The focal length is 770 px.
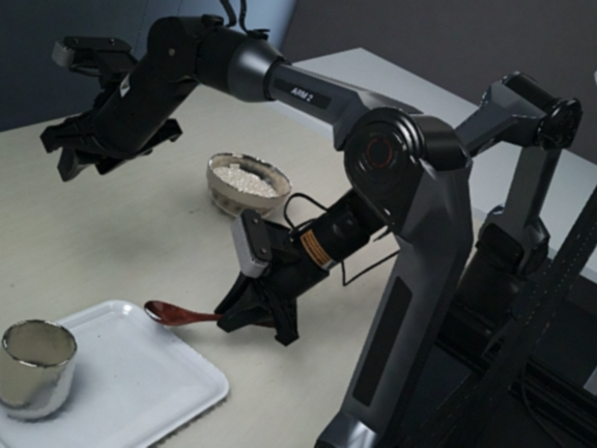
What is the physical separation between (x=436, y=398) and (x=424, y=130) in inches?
72.99

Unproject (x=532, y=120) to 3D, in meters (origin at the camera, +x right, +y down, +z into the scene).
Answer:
(0.274, -0.121, 0.897)

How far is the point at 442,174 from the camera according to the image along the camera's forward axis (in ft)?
1.901

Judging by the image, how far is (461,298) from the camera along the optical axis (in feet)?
3.968

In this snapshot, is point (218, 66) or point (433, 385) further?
point (433, 385)

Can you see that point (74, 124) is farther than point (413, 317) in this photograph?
Yes

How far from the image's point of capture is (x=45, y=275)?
0.972 metres

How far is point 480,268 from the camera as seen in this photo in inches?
46.43

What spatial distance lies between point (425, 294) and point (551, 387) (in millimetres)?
725

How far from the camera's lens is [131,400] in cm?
83.2

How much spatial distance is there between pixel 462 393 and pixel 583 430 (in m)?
0.183

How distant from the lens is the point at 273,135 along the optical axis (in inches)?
64.10

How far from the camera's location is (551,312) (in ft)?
2.789

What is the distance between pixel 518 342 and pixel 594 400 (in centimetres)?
40.9

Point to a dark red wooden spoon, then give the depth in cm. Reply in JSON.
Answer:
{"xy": [161, 308], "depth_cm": 90.4}

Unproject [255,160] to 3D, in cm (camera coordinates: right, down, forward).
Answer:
(-7.3, -10.9, 132.6)

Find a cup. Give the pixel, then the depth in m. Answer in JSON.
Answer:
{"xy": [29, 368], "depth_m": 0.718}

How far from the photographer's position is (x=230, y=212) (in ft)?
4.070

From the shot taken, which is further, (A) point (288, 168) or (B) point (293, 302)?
(A) point (288, 168)
